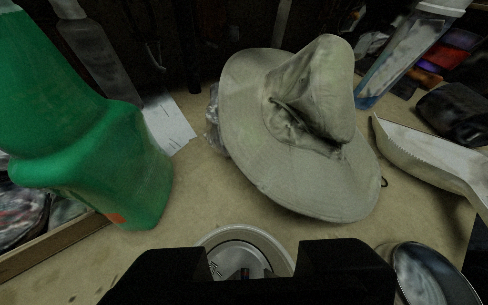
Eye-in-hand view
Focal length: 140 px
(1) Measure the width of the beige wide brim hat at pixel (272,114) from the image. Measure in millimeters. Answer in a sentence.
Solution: The width of the beige wide brim hat at pixel (272,114) is about 193 mm.
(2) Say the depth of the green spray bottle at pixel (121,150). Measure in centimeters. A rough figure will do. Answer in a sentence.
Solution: The estimated depth of the green spray bottle at pixel (121,150) from the camera is 12 cm.
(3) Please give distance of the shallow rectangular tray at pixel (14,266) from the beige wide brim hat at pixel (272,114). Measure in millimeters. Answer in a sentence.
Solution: The estimated distance from the beige wide brim hat at pixel (272,114) to the shallow rectangular tray at pixel (14,266) is 345 mm.
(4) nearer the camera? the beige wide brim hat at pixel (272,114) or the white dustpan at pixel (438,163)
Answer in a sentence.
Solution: Looking at the beige wide brim hat at pixel (272,114) and the white dustpan at pixel (438,163), the camera sits closer to the beige wide brim hat.
